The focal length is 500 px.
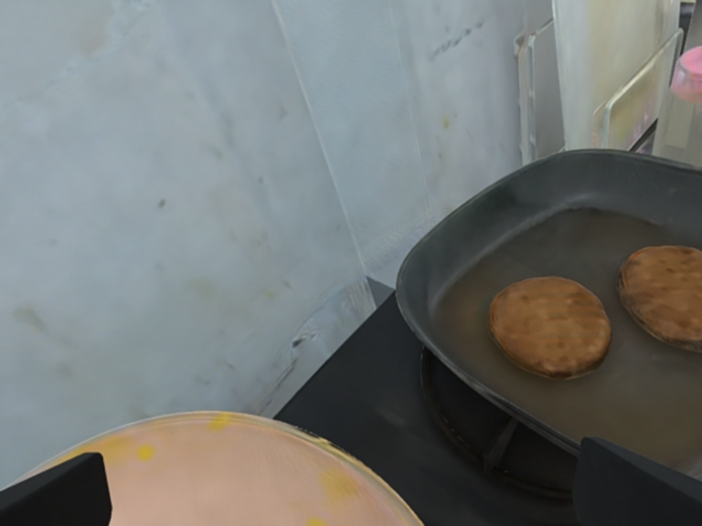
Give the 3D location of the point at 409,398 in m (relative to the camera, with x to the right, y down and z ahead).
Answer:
(0.045, 0.103, 0.382)

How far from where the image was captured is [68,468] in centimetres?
8.0

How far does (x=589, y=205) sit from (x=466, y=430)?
22.3 cm

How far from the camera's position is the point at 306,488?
0.271 m

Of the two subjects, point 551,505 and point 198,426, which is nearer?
point 198,426

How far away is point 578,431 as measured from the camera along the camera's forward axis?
29.8cm

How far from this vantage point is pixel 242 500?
292 millimetres

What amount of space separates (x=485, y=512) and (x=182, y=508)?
18.4 cm

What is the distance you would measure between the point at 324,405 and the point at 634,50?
53.3cm

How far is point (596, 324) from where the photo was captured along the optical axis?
1.085 ft

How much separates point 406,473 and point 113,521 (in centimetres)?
18.2

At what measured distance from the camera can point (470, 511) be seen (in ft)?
1.028

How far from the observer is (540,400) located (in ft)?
1.043

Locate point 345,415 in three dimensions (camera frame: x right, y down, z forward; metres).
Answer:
(-0.005, 0.117, 0.386)

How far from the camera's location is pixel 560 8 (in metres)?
0.478

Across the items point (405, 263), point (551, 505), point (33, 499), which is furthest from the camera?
point (405, 263)

